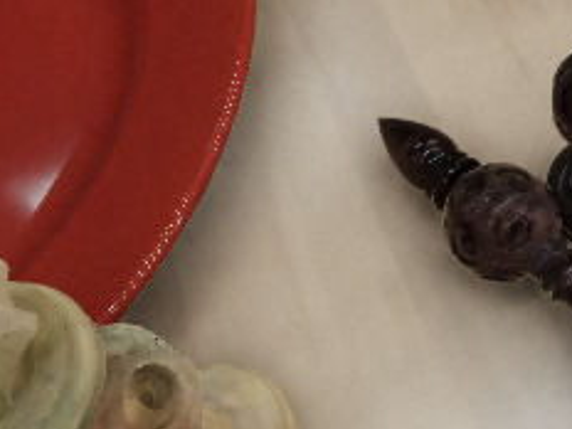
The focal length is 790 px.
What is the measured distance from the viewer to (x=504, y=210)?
0.543 feet

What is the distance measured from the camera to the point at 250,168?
221 millimetres

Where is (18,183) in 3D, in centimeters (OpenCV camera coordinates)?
(-7.0, -1.0, 23.7)

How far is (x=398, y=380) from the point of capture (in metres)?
0.184

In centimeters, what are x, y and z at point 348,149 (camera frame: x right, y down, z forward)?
(1.7, -1.8, 21.4)

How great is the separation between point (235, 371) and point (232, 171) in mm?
58

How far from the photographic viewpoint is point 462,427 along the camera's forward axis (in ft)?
0.576

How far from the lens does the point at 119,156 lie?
21.3 centimetres

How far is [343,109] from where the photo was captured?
22.0 centimetres

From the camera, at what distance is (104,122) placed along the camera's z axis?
23.8 cm

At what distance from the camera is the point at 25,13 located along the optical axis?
0.871 feet

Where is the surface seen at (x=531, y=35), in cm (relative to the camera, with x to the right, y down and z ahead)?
(6.8, -5.0, 21.1)

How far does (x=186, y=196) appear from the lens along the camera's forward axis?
0.192 meters
